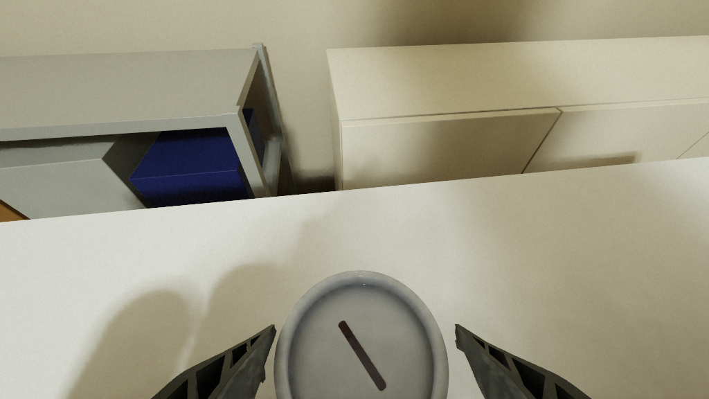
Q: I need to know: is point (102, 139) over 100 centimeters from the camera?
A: No.
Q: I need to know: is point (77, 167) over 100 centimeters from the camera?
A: No.
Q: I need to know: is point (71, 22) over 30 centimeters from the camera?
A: Yes.
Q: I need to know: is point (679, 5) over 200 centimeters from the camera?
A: No.
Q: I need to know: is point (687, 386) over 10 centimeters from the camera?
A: Yes.
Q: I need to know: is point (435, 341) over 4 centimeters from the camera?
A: Yes.
